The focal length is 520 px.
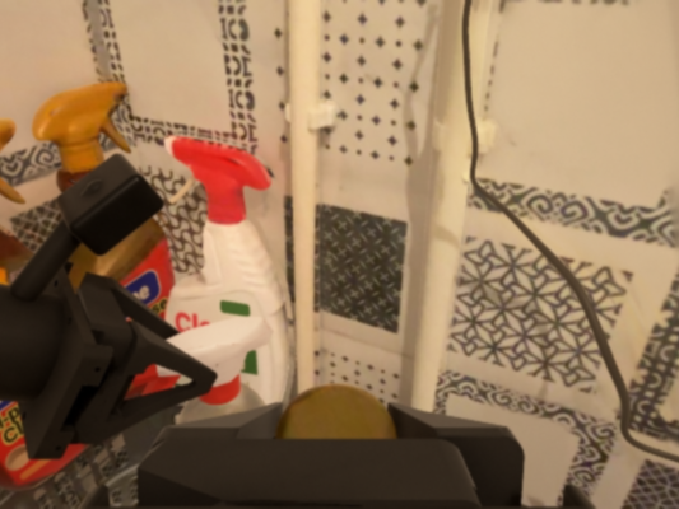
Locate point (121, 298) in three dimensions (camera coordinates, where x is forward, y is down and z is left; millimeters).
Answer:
(306, 26, 130)

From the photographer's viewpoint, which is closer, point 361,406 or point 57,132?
point 361,406

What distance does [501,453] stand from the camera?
12.0 centimetres

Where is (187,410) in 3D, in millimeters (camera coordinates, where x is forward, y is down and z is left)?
(359, 109, 106)

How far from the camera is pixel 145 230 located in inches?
16.82

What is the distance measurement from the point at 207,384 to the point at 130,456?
0.225 metres

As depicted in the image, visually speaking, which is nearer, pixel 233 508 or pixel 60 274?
pixel 233 508

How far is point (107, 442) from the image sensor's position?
46.5cm

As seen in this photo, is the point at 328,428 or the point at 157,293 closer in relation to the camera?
the point at 328,428

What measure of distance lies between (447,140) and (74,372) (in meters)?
0.223

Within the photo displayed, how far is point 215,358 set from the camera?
327 millimetres

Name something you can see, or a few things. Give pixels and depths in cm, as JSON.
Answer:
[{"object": "cream pipe", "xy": [306, 345], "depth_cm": 41.4}]

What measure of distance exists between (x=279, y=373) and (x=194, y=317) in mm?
89

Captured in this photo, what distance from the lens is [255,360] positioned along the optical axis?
42.2 centimetres

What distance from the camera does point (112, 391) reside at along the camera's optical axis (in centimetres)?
26.4

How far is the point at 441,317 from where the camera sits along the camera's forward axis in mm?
353

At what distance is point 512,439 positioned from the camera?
0.119 metres

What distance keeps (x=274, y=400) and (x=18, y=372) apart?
243 mm
